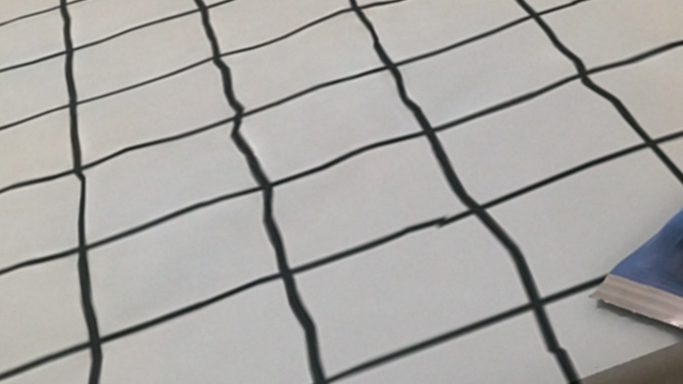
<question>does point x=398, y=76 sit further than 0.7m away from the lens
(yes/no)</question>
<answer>no</answer>
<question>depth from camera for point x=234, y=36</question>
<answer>About 0.357m.</answer>
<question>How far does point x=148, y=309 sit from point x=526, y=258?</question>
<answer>Close to 0.090m.</answer>
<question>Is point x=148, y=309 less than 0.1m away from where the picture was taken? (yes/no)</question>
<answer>no</answer>
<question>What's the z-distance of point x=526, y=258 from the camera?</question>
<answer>0.241m or so.</answer>
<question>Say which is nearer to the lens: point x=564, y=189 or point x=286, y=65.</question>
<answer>Point x=564, y=189 is nearer.</answer>
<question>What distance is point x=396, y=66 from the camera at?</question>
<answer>I'd say 0.320m.</answer>
